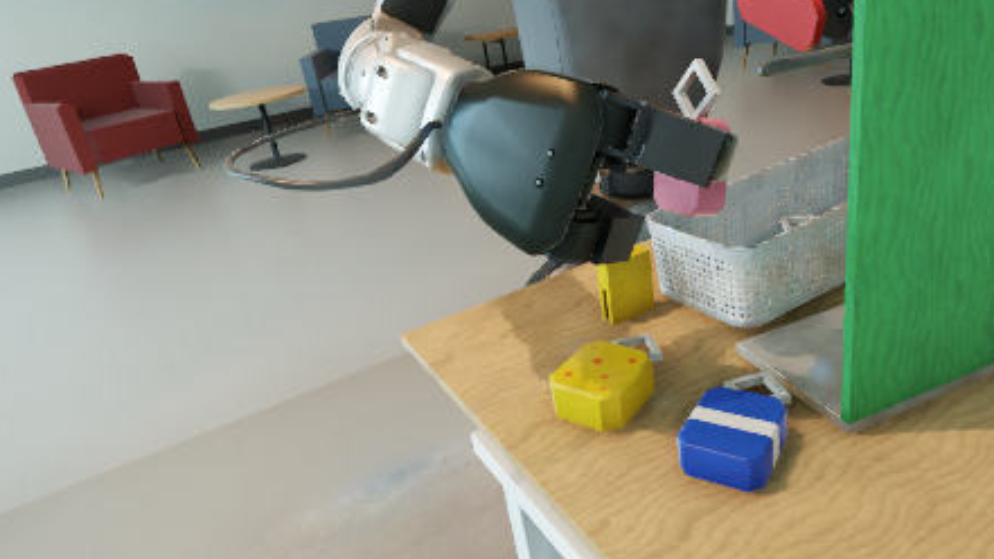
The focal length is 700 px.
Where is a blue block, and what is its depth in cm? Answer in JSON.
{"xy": [708, 447], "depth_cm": 32.3}
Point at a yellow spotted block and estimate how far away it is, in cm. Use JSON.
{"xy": [593, 400], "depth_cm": 36.7}
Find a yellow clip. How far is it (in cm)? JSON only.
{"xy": [632, 298], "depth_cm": 48.1}
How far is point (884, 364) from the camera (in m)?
0.34
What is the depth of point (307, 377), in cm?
200.0
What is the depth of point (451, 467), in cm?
155.0
